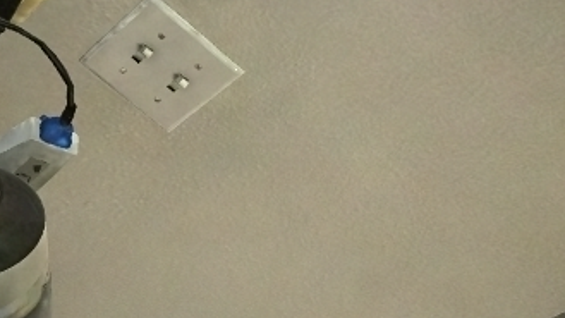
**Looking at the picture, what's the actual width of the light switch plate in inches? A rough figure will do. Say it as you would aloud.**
five inches

